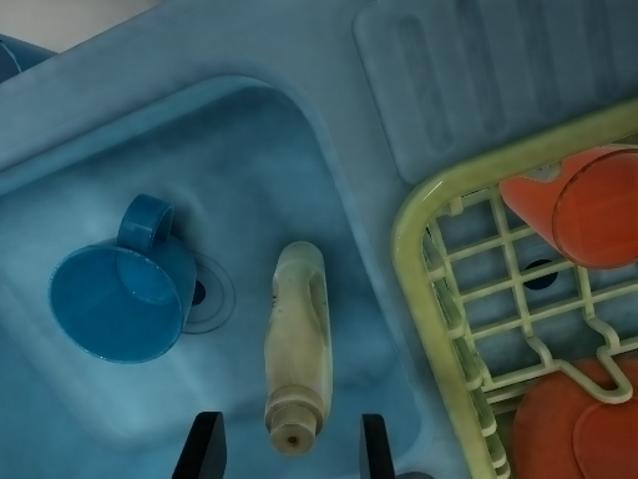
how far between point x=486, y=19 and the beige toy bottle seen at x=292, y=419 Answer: 12.6 centimetres
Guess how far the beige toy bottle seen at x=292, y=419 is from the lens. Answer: 11.5 centimetres
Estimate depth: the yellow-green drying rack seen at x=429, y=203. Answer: 11.6 centimetres
